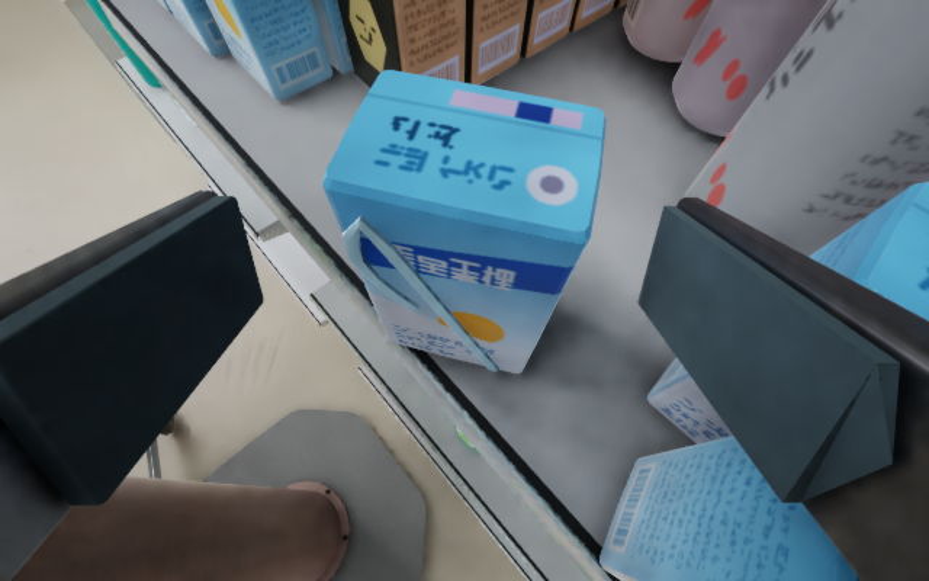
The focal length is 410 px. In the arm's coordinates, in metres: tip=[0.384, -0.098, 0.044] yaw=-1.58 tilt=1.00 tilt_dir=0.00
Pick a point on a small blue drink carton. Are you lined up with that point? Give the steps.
Small blue drink carton: at (482, 183)
Spot straight below the gripper: (453, 372)
Offset right in the picture ≈ 0.006 m
Offset up in the picture ≈ 0.011 m
Picture right, in the arm's axes = (cos(yaw), sin(yaw)) = (cos(-1.58), sin(-1.58)) = (-0.009, -1.000)
Picture up, in the arm's axes = (-sin(yaw), cos(yaw)) = (1.000, -0.009)
Move = offset right × picture right + offset up × picture up = 0.006 × (-0.009, -1.000) + 0.011 × (1.000, -0.009) = (0.011, -0.006) m
Goal = tip + move = (0.384, -0.098) + (0.011, -0.006) = (0.395, -0.104) m
Length of the move = √(0.011² + (-0.006)²) = 0.013 m
Lined up (within 0.02 m)? 0.013 < 0.02, so yes
